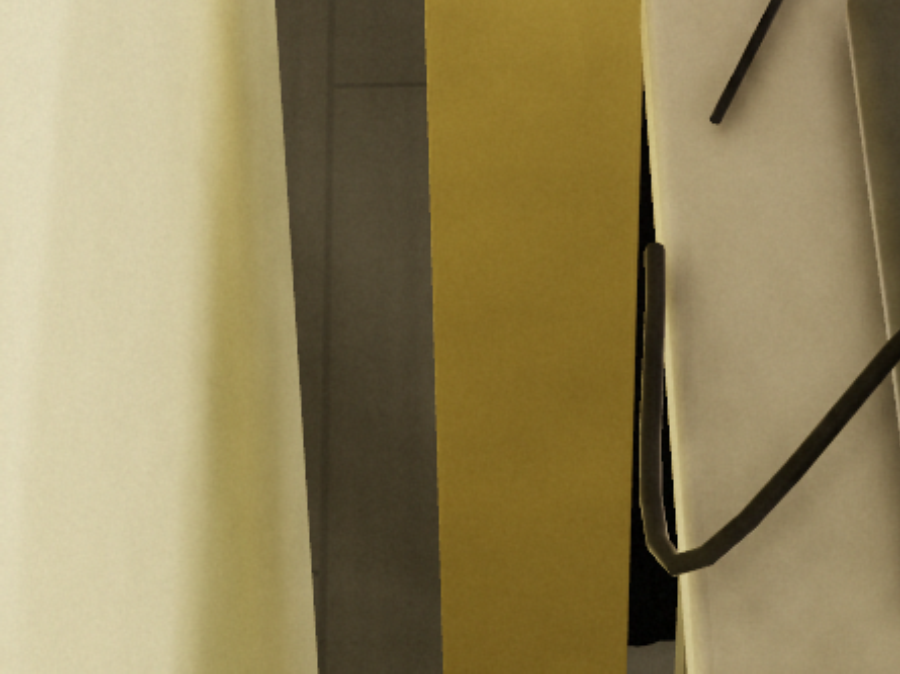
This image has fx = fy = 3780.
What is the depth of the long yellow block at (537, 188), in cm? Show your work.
Actual size ≈ 5.7 cm
Opposite edges: (431, 188), (638, 188)
Apparent size = 638 - 431 = 207 px
Depth = focal length · actual size / apparent size = 3780 · 5.7 / 207 = 104.1 cm
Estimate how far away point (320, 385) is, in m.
1.868
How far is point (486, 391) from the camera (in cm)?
110.1
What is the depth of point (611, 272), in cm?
106.9
